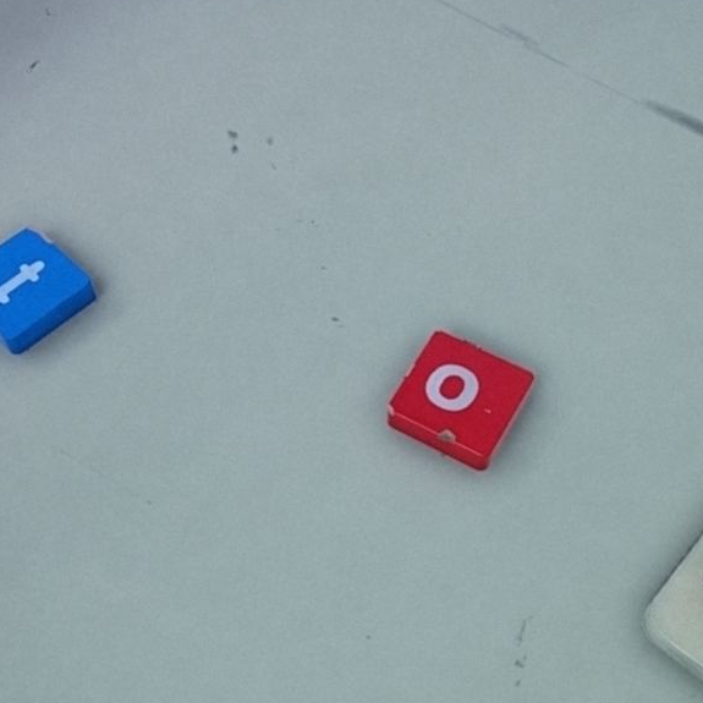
pixel (444,110) depth (inches)	14.0
viewer distance to pixel (169,659) (inches)	9.9
far object pixel (657,648) vs pixel (199,137)	pixel (199,137)
dist pixel (449,374) to pixel (657,648) (inches)	3.5
pixel (122,635) z-depth (inches)	10.0
Euclidean distance pixel (122,635) to pixel (444,110) (inches)	8.2
